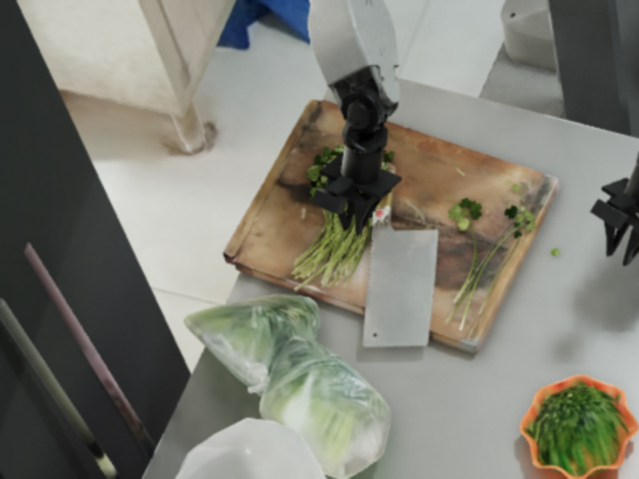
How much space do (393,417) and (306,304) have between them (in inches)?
8.33

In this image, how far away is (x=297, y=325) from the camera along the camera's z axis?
366.9 centimetres

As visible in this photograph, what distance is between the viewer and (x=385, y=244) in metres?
3.777

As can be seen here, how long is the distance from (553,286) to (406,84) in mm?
434

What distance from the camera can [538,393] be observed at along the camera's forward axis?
361.1 cm

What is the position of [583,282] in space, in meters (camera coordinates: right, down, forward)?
(0.386, 0.063, 3.725)

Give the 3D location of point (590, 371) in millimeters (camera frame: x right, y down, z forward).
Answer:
(387, 189, 3650)

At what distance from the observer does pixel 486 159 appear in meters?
3.830

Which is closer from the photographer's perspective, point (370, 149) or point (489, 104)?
point (370, 149)

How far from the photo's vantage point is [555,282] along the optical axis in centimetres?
373.3

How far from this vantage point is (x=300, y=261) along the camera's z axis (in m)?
3.774

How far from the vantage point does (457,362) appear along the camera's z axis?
3694 millimetres

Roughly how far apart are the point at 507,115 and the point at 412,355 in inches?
16.97

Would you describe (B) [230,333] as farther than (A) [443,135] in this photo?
No

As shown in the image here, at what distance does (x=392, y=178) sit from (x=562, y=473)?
1.646 feet

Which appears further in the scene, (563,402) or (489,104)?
(489,104)

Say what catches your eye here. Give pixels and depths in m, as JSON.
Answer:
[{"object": "cleaver knife", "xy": [410, 272], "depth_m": 3.747}, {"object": "wooden cutting board", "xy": [413, 198], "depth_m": 3.815}]

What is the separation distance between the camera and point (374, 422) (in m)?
3.593
